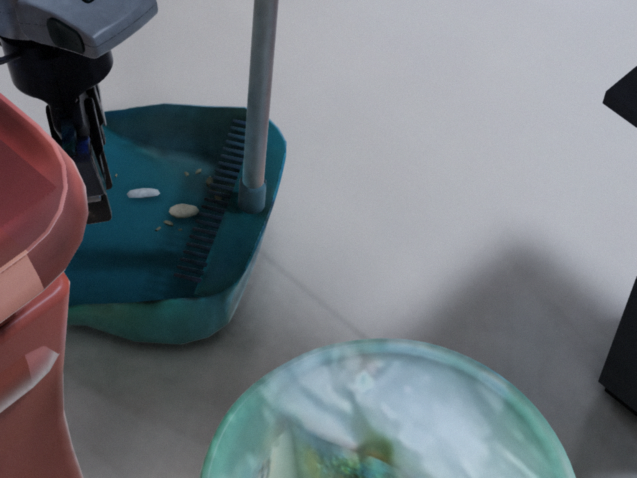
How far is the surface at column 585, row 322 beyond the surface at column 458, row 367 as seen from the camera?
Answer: 0.32 meters
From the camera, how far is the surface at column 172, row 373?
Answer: 1.53 meters
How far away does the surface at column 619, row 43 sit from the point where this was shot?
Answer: 1.80 meters
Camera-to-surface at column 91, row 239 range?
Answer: 1.60 meters
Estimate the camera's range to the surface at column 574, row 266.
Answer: 1.63 meters
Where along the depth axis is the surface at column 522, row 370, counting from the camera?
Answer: 1.56 meters
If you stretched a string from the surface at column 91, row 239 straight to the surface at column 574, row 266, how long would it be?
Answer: 0.43 meters
